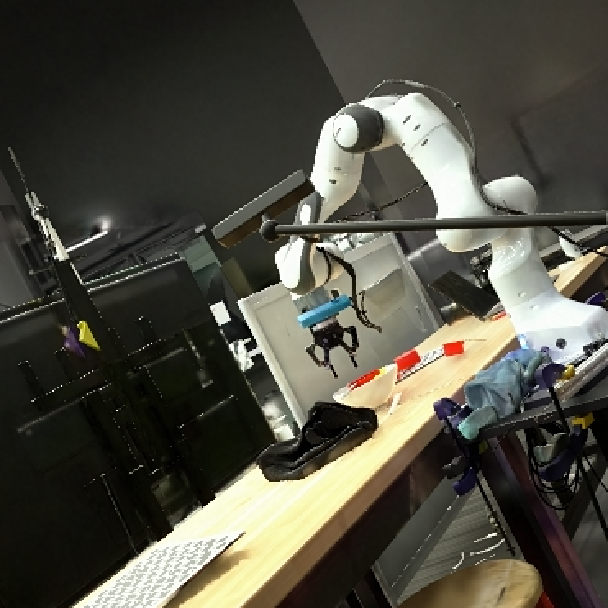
1. Say the depth of the black cloth at 346,431. Answer in a sentence.
Relative to the camera, the black cloth at 346,431 sits at a depth of 1.79 meters.
2. Pick the nearer of the checkered calibration plate and the grey-blue cloth at 495,400. Answer in a sentence.
Comparing how far the checkered calibration plate and the grey-blue cloth at 495,400 are from the camera, the nearer is the checkered calibration plate.
3. What length does the black cloth at 346,431 have? Answer in a sentence.
From one end to the other, the black cloth at 346,431 is roughly 0.26 meters.
4. Between the checkered calibration plate at 125,597 and the grey-blue cloth at 495,400, how far is it? Answer in a sentence.
Going straight from the grey-blue cloth at 495,400 to the checkered calibration plate at 125,597 covers 0.74 meters.
